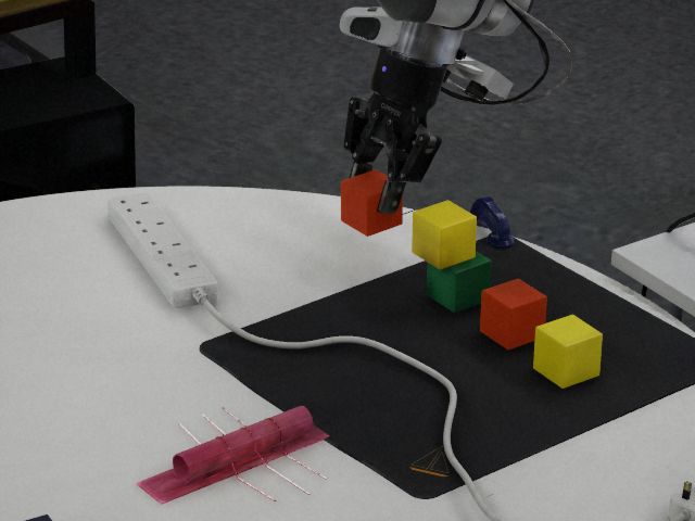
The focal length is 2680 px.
camera to the surface at x=356, y=470 distance pls
Give it in m. Answer: Approx. 2.58 meters
If I'm looking through this camera, how far away is the surface at x=250, y=254 (m)? Answer: Approx. 2.97 meters
Find the distance between the yellow cube at pixel x=440, y=237 and the camera. Give it in m. Answer: Approx. 2.82 meters
In the actual world, the white power strip at pixel x=175, y=282 is how far from the red cube at pixel x=355, y=199 (m)? Answer: Approx. 0.22 meters
Next, the distance between the yellow cube at pixel x=440, y=237 and the blue clamp at pixel x=485, y=213. Give it in m. Answer: Approx. 0.22 meters
What distance is the white power strip at pixel x=175, y=282 from the camera at (m)? Answer: Approx. 2.86 meters
How far from the camera would you say the blue clamp at pixel x=485, y=213 is (m)? Answer: Approx. 3.02 meters
